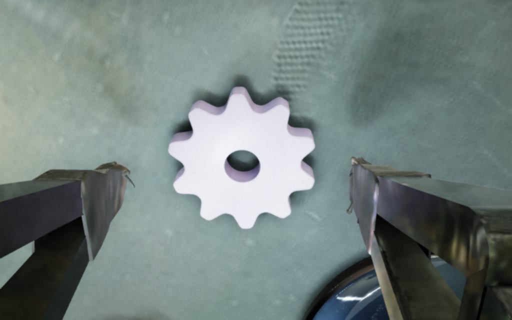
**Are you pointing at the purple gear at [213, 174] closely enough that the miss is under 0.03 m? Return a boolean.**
True

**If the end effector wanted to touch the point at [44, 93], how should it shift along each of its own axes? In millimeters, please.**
You'd move 71 mm left, 19 mm up and 27 mm forward.

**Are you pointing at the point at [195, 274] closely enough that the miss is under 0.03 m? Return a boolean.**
False

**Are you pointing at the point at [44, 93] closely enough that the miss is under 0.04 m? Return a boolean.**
False

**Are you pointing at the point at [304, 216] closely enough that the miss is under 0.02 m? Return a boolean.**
False

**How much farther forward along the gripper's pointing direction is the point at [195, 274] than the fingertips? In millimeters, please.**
24 mm from the fingertips.

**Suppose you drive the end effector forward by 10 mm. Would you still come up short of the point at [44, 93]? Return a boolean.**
True

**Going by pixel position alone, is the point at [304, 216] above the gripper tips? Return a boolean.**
False.

